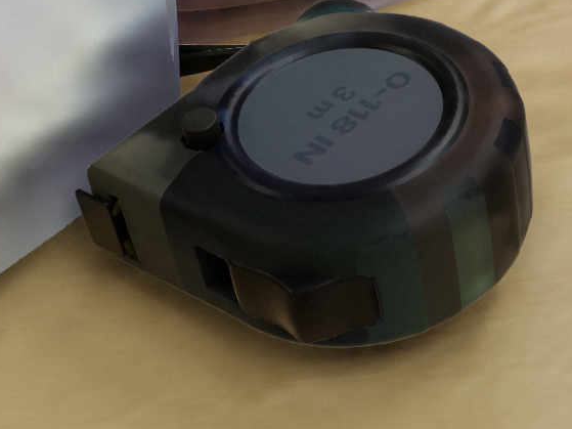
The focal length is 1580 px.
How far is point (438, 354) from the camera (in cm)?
26.6
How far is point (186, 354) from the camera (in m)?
0.27
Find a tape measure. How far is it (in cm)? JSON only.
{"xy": [377, 178], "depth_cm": 24.4}
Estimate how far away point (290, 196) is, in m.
0.24
